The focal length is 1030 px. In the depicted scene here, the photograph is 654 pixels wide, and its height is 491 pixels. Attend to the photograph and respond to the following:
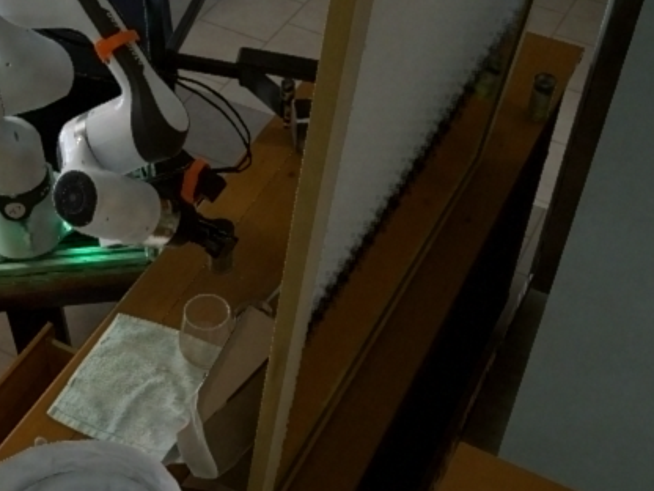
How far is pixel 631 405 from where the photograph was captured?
2219mm

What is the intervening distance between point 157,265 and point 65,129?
445 mm

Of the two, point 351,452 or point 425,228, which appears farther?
point 425,228

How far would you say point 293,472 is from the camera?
1.440 meters

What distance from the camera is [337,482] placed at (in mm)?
1471

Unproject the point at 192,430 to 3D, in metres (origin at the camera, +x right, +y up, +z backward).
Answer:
(-0.172, -0.237, -1.311)

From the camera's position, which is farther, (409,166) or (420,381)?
(420,381)

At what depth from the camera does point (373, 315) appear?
1.558m

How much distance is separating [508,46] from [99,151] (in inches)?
28.08

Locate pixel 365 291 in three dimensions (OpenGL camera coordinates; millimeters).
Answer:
(51, -62, -1389)

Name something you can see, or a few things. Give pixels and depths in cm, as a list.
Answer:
- framed panel (437, 79): 120.6 cm

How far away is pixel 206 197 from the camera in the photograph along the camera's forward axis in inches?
54.88

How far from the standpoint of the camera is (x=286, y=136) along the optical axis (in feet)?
6.523

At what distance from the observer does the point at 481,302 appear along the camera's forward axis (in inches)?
88.48

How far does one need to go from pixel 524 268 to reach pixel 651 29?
1.403 meters

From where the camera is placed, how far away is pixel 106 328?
1635 millimetres

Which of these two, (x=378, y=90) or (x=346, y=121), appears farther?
(x=378, y=90)

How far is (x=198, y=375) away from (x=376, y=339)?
0.291 m
